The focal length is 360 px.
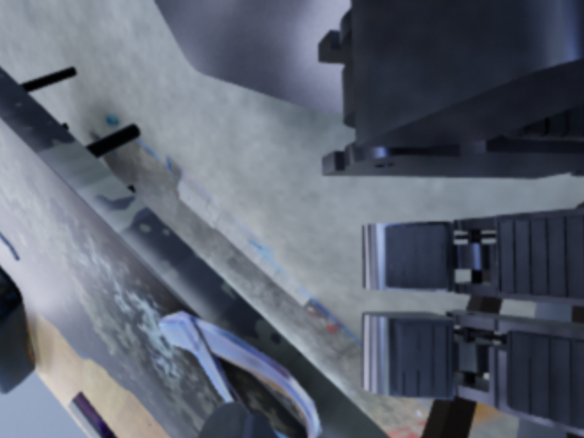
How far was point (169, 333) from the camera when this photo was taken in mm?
139

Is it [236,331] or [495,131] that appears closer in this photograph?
[495,131]

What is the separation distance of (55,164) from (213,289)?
0.09 metres

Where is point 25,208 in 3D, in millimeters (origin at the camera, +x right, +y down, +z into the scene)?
(-158, -5, 183)

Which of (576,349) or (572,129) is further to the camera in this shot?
(576,349)

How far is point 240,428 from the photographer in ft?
0.25

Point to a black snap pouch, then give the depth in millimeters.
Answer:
(95, 428), 311 millimeters

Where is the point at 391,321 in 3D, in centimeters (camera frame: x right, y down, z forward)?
(2.6, 3.1, 11.2)

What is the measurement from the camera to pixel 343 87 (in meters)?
0.07

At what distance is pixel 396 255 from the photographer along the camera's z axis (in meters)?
0.13

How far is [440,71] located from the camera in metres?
0.04

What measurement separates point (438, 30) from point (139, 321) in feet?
0.56

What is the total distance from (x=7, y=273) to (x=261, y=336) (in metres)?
0.28

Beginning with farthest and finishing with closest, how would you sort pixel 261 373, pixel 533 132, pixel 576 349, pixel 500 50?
pixel 261 373 > pixel 576 349 > pixel 533 132 > pixel 500 50

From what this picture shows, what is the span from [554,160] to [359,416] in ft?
0.37

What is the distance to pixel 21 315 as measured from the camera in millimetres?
288

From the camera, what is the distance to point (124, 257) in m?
0.15

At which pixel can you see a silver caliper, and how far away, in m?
[199,340], 0.135 m

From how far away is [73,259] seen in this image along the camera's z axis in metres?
0.18
